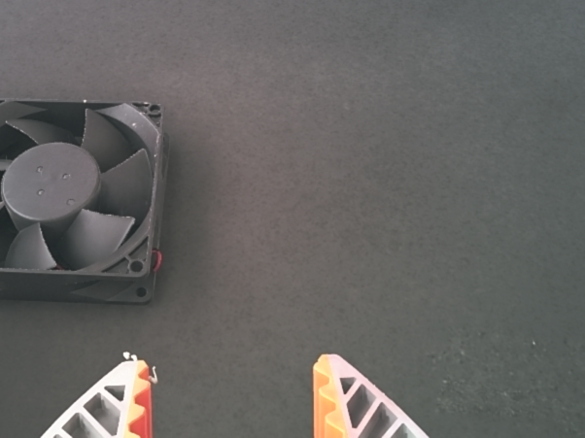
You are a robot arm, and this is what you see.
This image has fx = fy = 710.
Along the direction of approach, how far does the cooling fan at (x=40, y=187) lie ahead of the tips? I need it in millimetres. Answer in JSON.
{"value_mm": 194}

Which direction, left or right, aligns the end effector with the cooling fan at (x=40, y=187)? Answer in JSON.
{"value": "left"}

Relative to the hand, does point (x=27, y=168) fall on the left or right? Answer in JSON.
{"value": "left"}

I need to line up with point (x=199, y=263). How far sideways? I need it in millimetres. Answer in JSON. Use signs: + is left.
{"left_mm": 11}

